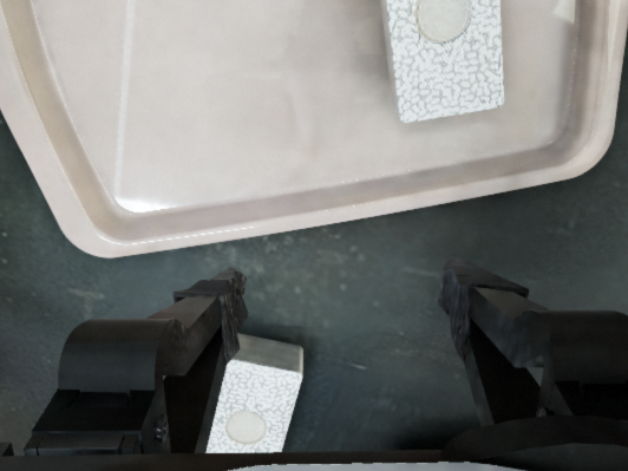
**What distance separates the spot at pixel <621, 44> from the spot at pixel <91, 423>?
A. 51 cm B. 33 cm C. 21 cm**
C

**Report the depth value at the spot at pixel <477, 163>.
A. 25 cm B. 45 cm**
A

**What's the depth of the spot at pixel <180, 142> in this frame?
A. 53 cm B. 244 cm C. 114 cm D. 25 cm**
D

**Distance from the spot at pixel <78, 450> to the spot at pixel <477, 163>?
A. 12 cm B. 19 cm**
B

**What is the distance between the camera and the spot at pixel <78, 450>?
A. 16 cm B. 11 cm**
B

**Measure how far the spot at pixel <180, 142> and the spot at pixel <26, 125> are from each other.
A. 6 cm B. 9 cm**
A

